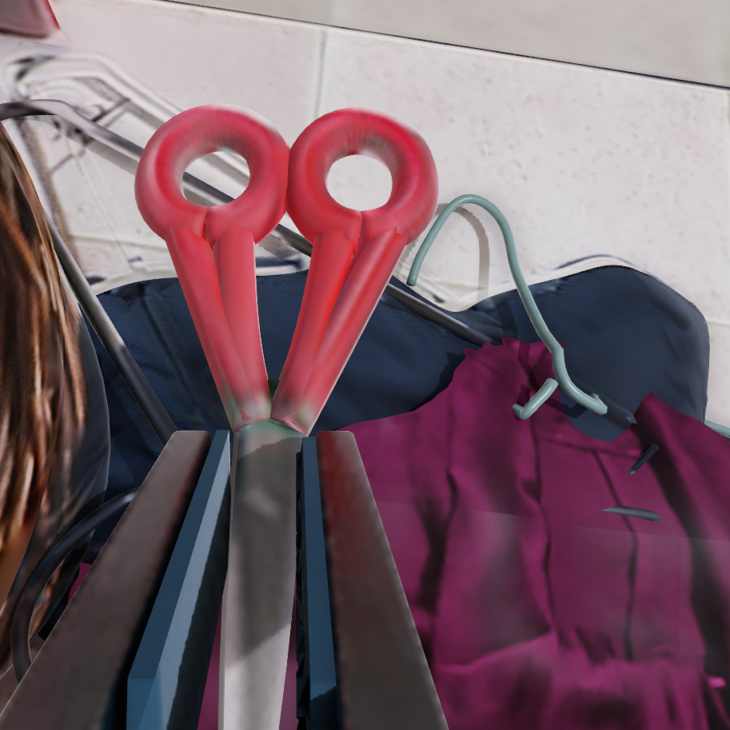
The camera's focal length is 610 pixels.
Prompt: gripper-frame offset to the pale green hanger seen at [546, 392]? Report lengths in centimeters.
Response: 11.6 centimetres to the right, 3.5 centimetres down, 16.6 centimetres forward

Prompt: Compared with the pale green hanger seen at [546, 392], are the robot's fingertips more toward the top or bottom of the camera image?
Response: bottom

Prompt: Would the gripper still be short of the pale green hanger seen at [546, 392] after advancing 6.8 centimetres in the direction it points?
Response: yes

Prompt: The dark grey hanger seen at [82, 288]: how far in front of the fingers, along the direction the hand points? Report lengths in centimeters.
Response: around 17.9 centimetres

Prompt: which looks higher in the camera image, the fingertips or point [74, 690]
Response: the fingertips

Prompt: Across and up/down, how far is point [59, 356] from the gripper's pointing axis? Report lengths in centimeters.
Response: 9.6 centimetres to the left, 1.8 centimetres down

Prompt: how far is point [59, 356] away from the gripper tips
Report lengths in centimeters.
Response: around 19.1 centimetres

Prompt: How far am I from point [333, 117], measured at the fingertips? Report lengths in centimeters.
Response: around 7.9 centimetres

